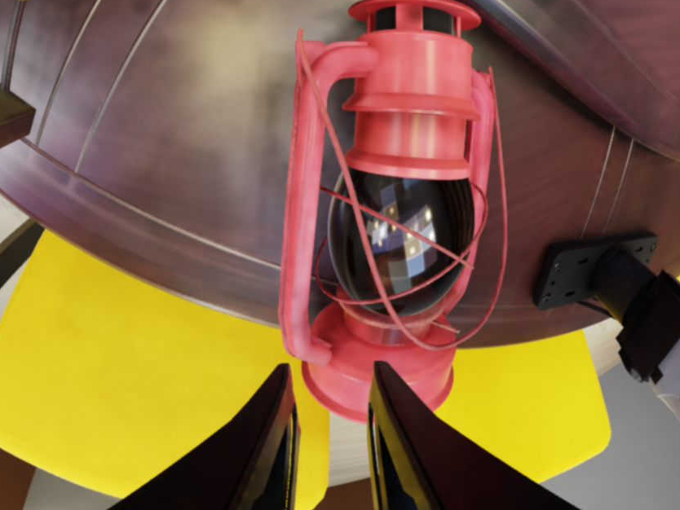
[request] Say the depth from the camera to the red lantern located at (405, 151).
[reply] Roughly 14.3 cm.
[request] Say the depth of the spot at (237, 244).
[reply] Roughly 23.3 cm.
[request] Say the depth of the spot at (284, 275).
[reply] Roughly 16.0 cm.
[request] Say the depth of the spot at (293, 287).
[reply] Roughly 15.8 cm.
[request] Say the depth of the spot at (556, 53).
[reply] Roughly 14.3 cm.
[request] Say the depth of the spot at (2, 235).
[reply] Roughly 88.3 cm.
